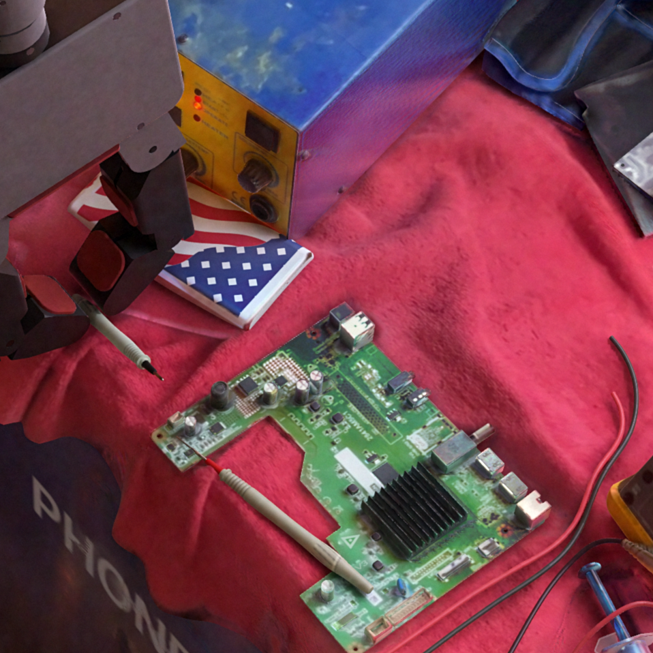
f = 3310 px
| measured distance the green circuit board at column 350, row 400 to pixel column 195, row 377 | 0.1 meters |
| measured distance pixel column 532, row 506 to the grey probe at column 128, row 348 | 0.3 meters |
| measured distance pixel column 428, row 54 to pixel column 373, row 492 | 0.3 meters |
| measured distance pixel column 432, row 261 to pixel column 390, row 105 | 0.1 meters |
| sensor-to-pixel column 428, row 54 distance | 2.1 meters |
